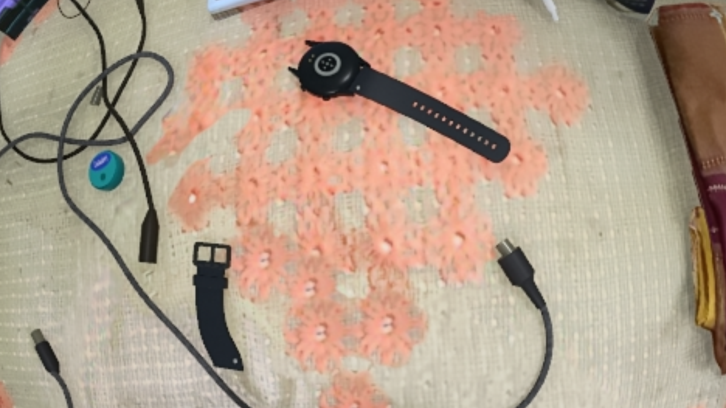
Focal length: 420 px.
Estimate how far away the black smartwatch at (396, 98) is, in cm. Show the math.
Actual size ≈ 16.0 cm
Opposite edges: (301, 57), (510, 147)
Size in the image = √((510 − 301)² + (147 − 57)²) = 228 px
Distance = focal length × actual size ÷ size in the image = 420 × 16.0 ÷ 228 = 29.5 cm
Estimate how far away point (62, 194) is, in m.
0.278
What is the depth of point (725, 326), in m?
0.231
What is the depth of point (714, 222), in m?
0.240
